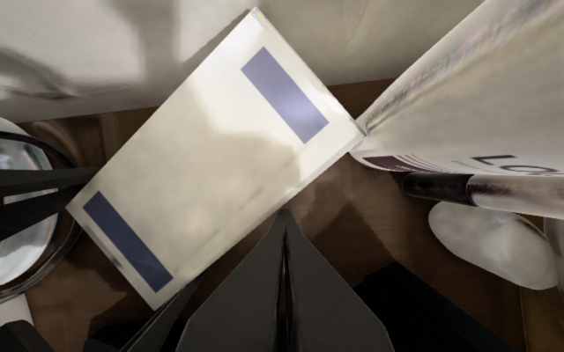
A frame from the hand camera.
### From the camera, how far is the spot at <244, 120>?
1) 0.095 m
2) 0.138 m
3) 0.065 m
1)

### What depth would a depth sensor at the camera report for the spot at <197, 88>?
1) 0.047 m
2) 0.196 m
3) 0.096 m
3)

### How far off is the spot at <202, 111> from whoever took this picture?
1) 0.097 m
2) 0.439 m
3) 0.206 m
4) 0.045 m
1)

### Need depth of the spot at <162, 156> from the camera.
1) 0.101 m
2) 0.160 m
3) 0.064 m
1)

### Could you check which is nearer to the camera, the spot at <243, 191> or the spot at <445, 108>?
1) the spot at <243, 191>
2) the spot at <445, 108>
2)

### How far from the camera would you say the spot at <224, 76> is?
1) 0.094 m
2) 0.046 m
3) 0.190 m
1)

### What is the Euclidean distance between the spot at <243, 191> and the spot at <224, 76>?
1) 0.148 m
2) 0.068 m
2)

